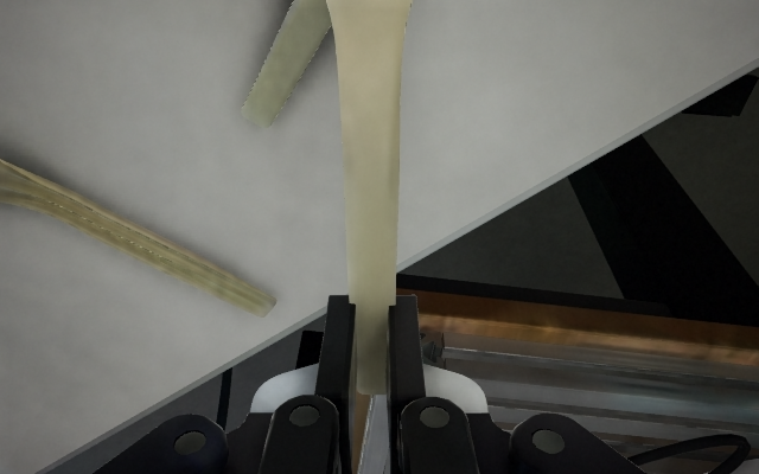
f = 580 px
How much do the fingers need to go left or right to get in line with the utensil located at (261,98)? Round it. Roughly 3 cm left for the utensil located at (261,98).
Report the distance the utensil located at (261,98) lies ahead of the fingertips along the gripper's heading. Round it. I'd say 5 cm.
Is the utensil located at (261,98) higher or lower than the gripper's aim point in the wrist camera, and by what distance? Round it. It's 5 cm up.
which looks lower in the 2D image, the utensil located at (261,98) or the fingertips In the 2D image, the fingertips appear lower than the utensil located at (261,98).
